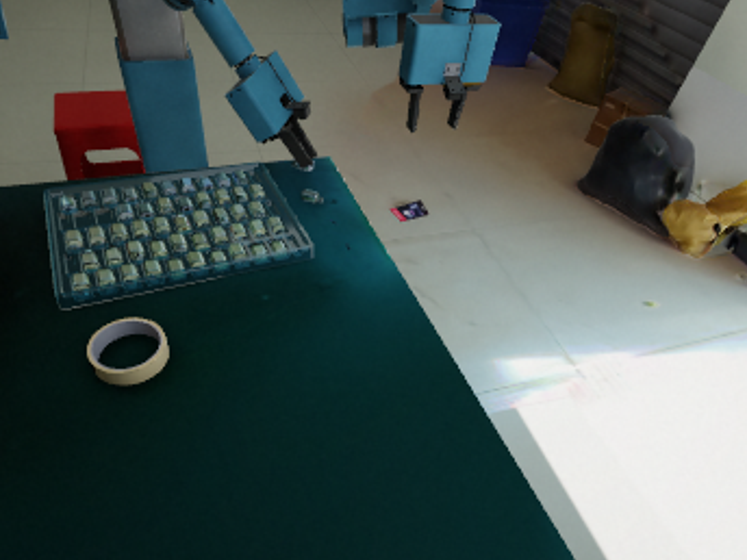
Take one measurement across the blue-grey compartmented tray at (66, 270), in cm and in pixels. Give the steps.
Real size: about 36.1 cm
Edge pixels: (50, 250), (286, 201)
Size in pixels = sqrt((286 - 50)^2 + (250 - 201)^2) = 241 px
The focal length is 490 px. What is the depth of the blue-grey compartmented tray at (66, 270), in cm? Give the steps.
Depth = focal length * real size / size in pixels = 490 * 36.1 / 241 = 73.4 cm
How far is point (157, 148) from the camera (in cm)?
109.6
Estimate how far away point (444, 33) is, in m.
0.72
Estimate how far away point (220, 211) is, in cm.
79.8
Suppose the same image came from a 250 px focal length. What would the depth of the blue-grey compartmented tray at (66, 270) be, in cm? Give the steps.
Depth = focal length * real size / size in pixels = 250 * 36.1 / 241 = 37.4 cm
